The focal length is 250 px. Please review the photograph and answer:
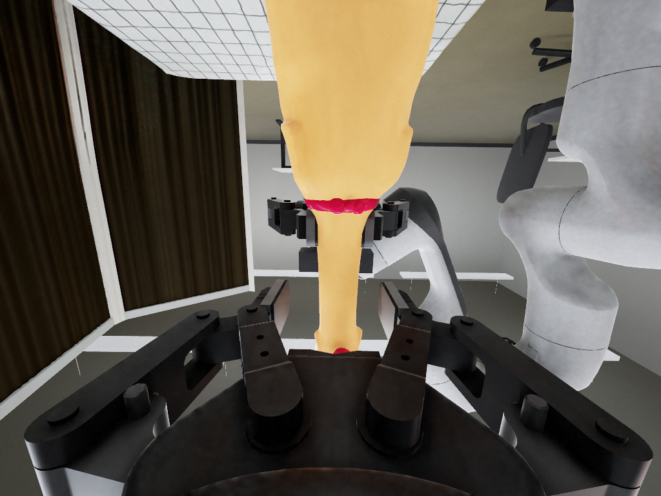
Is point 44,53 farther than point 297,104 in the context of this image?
Yes

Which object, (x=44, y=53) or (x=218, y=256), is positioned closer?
(x=44, y=53)

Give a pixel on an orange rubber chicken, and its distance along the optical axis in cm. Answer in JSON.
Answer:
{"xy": [341, 73], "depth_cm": 10.7}

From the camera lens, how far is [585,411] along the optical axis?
0.201ft

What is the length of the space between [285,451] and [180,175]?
1087 mm

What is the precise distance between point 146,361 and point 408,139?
0.14m

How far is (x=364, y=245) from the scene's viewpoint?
0.471 ft

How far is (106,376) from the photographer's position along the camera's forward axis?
7.0cm

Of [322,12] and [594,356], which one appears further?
[594,356]

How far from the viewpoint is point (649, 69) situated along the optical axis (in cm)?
30.0

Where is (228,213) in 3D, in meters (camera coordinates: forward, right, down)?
(1.065, -0.438, -0.148)

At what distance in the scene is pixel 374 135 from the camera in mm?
114

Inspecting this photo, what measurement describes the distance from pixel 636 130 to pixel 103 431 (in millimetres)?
543

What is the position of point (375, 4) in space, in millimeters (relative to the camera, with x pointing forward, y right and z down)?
(102, 18, -100)

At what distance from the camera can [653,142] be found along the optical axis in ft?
1.02

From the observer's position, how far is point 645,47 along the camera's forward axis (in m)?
0.30

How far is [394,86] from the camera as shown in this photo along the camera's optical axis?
0.365 ft

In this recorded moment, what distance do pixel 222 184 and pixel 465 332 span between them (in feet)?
3.60
